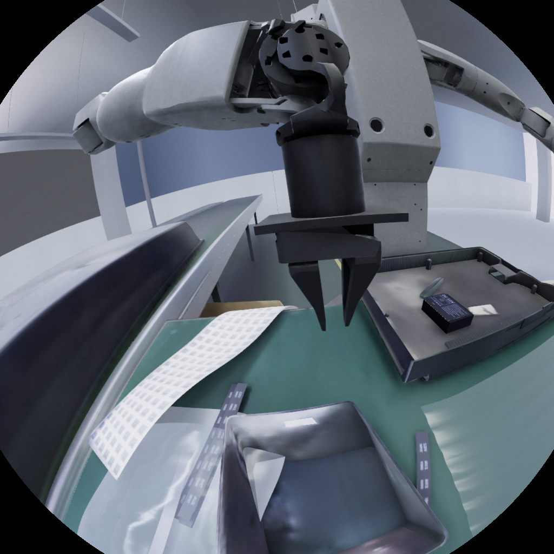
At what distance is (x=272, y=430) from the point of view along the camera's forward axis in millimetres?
154

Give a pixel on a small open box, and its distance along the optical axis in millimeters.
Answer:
(336, 504), 104 millimeters

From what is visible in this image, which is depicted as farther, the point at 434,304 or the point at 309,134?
the point at 434,304

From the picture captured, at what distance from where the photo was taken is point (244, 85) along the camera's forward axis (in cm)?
15.2

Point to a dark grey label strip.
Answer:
(234, 398)

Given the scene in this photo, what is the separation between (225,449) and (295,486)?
2.79 inches

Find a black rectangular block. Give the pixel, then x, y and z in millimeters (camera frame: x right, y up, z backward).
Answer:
(449,309), at (257, -48, -264)

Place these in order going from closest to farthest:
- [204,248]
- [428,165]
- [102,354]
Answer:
[102,354] → [428,165] → [204,248]

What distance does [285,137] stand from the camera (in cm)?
12.9

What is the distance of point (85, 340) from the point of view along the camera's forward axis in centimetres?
24.1

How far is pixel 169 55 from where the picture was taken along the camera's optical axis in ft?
0.387

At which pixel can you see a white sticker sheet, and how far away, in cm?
[183,371], 24.4 cm

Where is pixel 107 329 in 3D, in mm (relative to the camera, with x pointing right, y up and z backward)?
(-286, -89, -296)

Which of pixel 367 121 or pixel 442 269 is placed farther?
pixel 442 269

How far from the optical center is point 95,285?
0.972 feet

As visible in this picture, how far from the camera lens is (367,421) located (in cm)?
13.0

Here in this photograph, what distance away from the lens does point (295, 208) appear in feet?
0.494

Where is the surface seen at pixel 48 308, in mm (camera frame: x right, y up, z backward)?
(-308, -42, -188)

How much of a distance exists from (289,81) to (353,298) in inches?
6.38

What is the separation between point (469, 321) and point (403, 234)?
266mm

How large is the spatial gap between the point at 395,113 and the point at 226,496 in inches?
21.37
